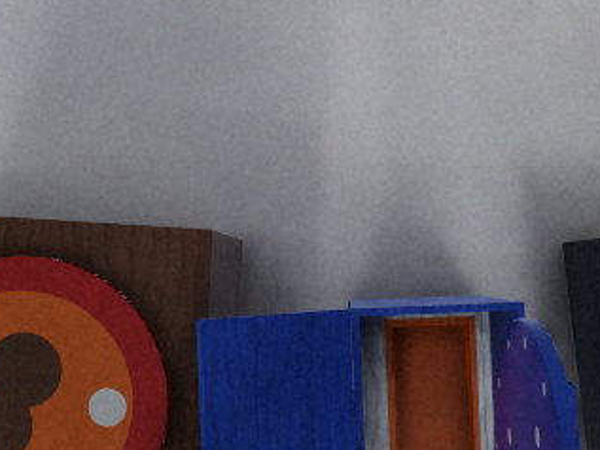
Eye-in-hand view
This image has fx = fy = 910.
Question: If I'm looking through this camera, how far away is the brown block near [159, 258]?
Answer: I'd estimate 29.1 cm.

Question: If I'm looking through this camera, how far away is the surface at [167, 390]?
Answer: I'd estimate 28.5 cm.

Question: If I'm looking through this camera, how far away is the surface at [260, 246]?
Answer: I'd estimate 38.2 cm.

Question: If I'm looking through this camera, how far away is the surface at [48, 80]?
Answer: I'd estimate 39.0 cm.

